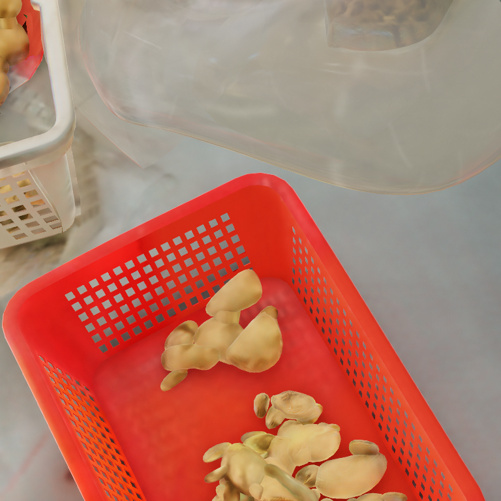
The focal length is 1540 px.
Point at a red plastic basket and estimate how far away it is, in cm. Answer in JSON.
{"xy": [220, 409], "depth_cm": 117.1}
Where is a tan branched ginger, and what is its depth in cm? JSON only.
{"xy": [234, 467], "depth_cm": 109.7}
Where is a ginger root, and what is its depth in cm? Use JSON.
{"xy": [261, 343], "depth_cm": 113.2}
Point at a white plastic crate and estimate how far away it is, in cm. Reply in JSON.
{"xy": [47, 122], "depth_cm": 135.0}
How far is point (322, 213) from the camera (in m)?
1.252
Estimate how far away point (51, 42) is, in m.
1.181
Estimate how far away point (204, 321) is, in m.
1.213
